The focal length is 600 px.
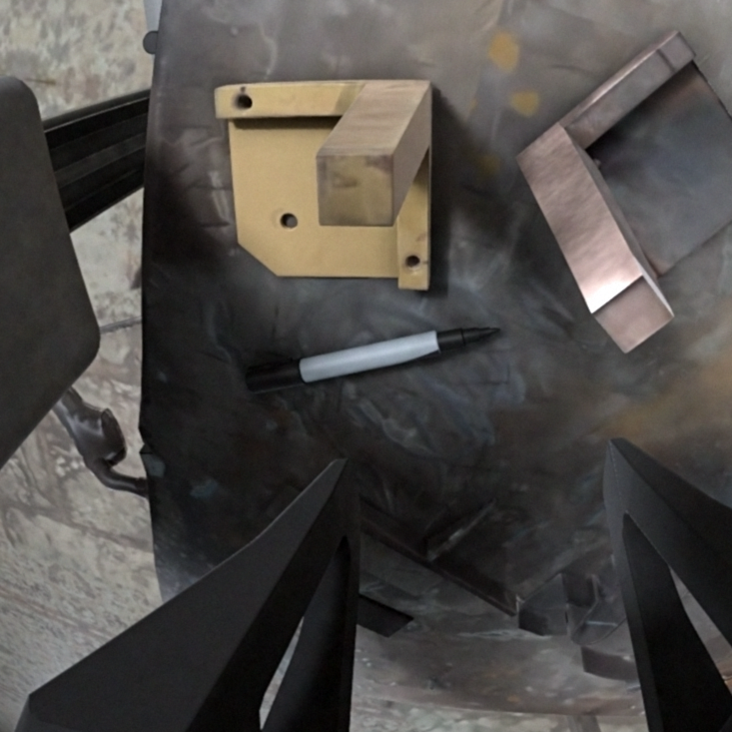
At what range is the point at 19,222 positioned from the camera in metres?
0.246

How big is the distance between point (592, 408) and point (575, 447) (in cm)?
3.5

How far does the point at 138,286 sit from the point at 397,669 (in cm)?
106.2

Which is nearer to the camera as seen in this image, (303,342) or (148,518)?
(303,342)

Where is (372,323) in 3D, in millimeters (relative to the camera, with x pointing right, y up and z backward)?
(4, 26, -367)

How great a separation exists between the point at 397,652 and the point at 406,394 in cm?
32.3

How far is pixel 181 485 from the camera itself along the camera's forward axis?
471 mm

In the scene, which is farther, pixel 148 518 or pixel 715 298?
pixel 148 518

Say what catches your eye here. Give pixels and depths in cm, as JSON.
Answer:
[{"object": "yellow bracket", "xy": [373, 173], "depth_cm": 12.0}]

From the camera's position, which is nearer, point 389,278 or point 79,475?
point 389,278

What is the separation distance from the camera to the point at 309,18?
276 mm

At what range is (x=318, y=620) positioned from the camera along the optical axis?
98 millimetres

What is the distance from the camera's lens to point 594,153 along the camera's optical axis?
0.946ft

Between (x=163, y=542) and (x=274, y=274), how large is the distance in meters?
0.300

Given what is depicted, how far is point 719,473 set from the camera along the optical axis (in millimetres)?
396

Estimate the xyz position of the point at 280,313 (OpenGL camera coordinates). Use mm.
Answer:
(-54, 33, -372)

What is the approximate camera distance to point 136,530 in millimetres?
1816

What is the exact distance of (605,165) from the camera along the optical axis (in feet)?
0.954
